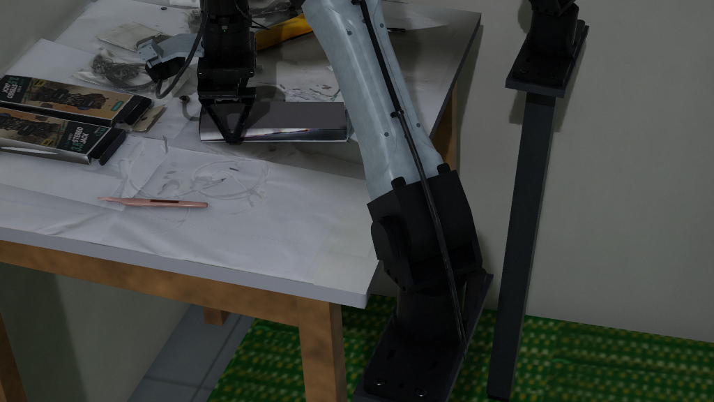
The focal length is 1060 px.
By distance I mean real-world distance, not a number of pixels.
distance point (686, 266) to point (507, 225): 0.32 metres.
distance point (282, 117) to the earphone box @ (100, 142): 0.22 metres.
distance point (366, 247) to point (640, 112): 0.79 metres.
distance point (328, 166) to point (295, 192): 0.07 metres.
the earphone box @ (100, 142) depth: 1.27 metres.
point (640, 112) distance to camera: 1.75 metres.
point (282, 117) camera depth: 1.32 metres.
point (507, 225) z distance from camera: 1.95 metres.
